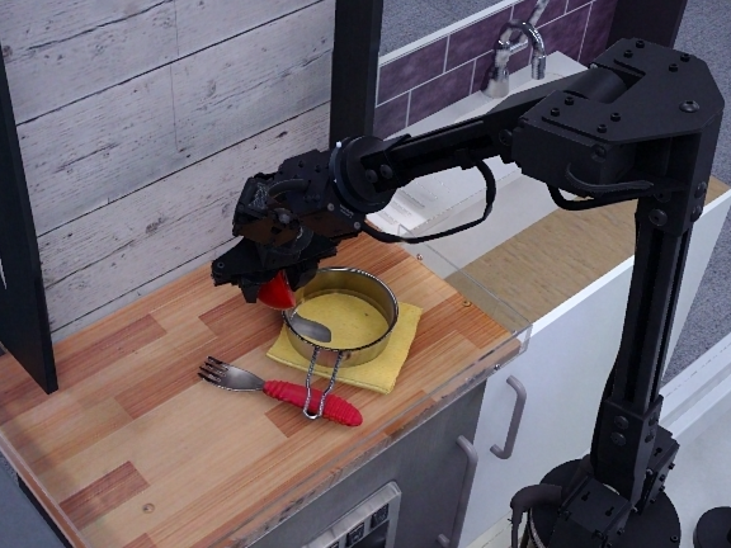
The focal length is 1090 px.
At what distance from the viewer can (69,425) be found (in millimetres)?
860

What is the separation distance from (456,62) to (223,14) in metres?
0.382

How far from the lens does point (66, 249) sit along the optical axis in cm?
86.7

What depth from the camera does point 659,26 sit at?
1.293 metres

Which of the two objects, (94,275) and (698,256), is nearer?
(94,275)

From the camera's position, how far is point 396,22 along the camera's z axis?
7.778 feet

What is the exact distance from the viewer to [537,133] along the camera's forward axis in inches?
19.83

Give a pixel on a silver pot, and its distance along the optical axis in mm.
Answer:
(342, 277), 962 mm

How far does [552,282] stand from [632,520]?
0.507 metres

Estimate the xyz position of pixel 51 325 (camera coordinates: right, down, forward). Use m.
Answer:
(-0.264, 0.043, 0.906)

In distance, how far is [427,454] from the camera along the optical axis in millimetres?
1006

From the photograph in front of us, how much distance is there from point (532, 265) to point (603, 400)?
569 millimetres

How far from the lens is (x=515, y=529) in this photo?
0.685 metres

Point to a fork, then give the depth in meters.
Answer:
(276, 391), 0.884 meters

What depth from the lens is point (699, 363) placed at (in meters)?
0.957

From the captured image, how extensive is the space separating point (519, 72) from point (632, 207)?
205 mm

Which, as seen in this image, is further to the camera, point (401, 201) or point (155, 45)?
point (401, 201)

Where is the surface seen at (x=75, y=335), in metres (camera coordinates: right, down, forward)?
(-0.249, 0.053, 0.928)

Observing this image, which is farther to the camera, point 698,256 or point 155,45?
point 698,256
